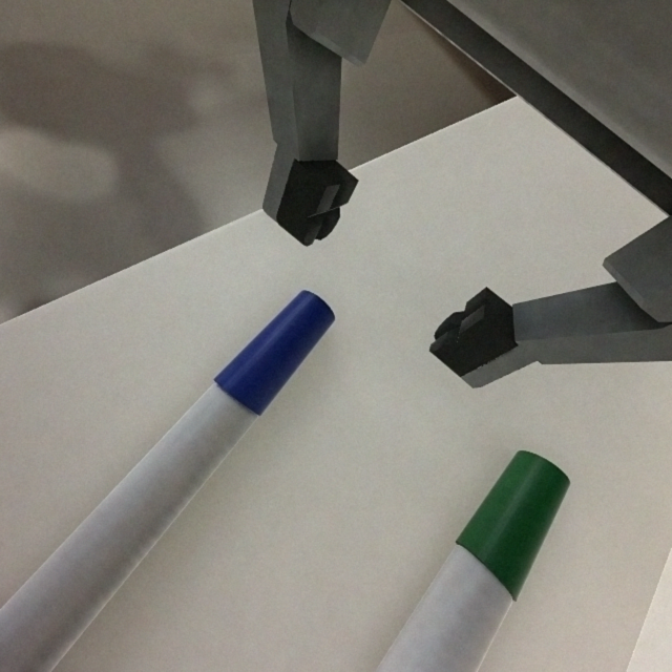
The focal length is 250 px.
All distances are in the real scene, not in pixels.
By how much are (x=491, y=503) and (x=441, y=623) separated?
3.7cm

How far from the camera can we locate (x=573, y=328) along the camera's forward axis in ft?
0.157

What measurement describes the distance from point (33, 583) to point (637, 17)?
0.130 m

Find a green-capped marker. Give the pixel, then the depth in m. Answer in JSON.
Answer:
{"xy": [442, 624], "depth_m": 0.069}

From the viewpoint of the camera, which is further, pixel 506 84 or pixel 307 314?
pixel 307 314

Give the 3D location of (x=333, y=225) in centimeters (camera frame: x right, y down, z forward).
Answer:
(-0.1, -3.3, 7.4)

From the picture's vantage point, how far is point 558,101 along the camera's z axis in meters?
0.046

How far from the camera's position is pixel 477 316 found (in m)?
0.056

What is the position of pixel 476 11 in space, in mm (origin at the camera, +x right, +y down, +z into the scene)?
(17, -39, 29)

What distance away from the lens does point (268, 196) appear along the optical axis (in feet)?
0.203

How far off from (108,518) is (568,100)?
129 millimetres

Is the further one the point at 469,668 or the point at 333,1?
the point at 469,668

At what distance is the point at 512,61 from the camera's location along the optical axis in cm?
4.6

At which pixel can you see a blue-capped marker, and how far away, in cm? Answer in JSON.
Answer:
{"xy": [83, 570], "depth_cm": 5.4}

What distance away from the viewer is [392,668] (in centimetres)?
6.7

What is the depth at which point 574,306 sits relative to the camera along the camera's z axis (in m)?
0.053

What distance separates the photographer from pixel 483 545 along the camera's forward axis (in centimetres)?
7.7

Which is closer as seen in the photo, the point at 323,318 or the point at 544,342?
the point at 544,342

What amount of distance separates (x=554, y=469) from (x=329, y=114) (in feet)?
0.423
